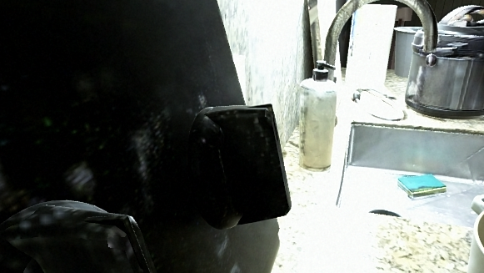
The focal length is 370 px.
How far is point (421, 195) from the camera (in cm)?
98.3
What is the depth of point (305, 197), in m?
0.679
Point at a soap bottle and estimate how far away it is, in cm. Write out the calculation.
Position in the image: (317, 138)
Edge pixels: (316, 171), (319, 61)
Size in pixels = √((319 - 316)² + (171 - 61)²) = 110 px
Real size ≈ 21.4 cm
Depth = focal length · real size / size in pixels = 370 · 21.4 / 110 = 72.0 cm
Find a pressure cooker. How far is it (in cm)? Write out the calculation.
Position in the image: (456, 70)
Edge pixels: (452, 119), (467, 6)
Size in pixels = √((467 - 452)² + (119 - 6)²) = 114 px
Real size ≈ 30.9 cm
Depth = focal length · real size / size in pixels = 370 · 30.9 / 114 = 100.3 cm
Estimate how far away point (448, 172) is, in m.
1.059
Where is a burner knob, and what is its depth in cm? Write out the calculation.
Position in the image: (237, 177)
Edge pixels: (223, 106), (246, 223)
Size in pixels = √((246 - 223)² + (223 - 106)²) = 119 px
Real size ≈ 4.3 cm
Depth = focal length · real size / size in pixels = 370 · 4.3 / 119 = 13.4 cm
